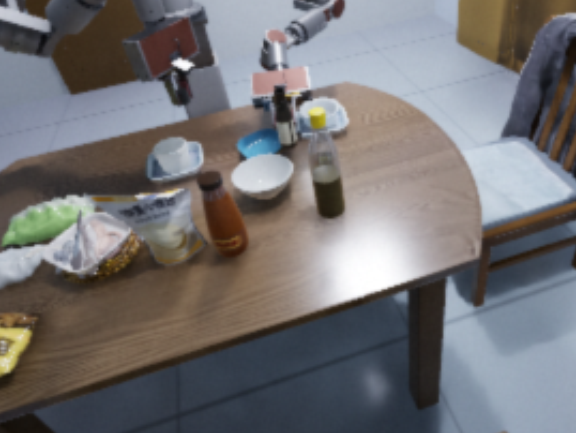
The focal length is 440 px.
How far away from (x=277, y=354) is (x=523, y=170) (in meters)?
1.065

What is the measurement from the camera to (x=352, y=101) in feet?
4.411

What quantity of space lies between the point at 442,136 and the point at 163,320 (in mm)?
796

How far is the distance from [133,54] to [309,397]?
1125 mm

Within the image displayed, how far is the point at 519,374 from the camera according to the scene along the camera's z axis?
1.374 metres

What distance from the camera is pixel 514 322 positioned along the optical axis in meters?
1.497

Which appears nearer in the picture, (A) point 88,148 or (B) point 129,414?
(A) point 88,148

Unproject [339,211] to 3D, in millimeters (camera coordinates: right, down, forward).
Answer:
(118, -17, 965)

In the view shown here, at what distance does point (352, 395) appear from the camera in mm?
1443

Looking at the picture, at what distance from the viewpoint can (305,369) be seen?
153.9 cm

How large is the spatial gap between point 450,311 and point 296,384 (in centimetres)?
59.2

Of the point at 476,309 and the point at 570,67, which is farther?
the point at 476,309

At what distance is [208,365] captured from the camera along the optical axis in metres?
1.627

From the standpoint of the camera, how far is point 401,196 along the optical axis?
98.8 cm

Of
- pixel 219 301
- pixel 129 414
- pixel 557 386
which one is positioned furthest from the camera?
pixel 129 414

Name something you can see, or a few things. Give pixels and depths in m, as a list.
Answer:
- white tray (86, 249): 0.990 m
- orange sauce bottle (232, 226): 0.891 m
- flour bag (155, 211): 0.886 m
- large white bowl (258, 178): 1.103 m
- dark soy sauce bottle (290, 142): 1.103 m
- white packet (9, 271): 0.995 m

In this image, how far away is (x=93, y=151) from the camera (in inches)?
54.39

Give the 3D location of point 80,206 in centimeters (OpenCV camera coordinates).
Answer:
(-48.1, -3.1, 110.9)
